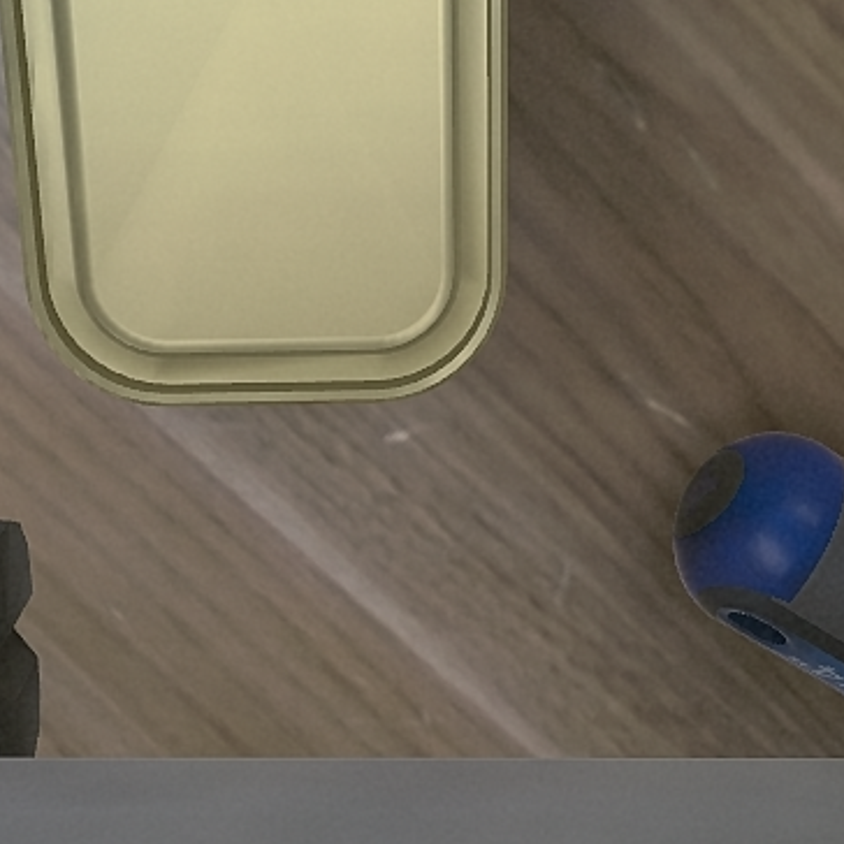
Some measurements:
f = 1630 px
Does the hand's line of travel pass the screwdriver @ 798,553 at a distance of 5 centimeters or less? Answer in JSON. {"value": false}
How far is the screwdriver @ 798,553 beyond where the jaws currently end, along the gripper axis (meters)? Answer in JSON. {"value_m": 0.137}
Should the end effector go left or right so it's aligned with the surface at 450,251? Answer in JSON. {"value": "left"}
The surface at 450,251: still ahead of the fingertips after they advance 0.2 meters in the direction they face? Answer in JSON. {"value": false}
